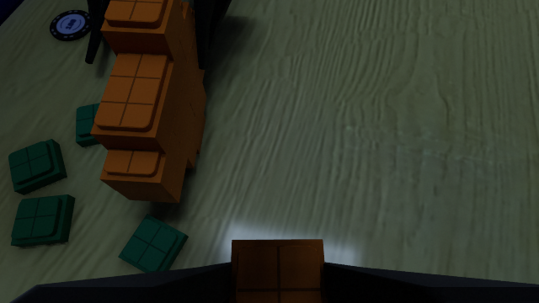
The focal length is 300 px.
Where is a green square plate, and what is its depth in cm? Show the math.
Location: (161, 249)
Edge pixels: (133, 234), (175, 259)
Size in pixels = sqrt((175 - 133)**2 + (259 - 234)**2) = 49 px
Real size ~ 3.2 cm
Depth = focal length * real size / size in pixels = 300 * 3.2 / 49 = 19.6 cm
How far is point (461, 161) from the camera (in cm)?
23.7
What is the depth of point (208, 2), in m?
0.19
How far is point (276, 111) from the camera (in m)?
0.26
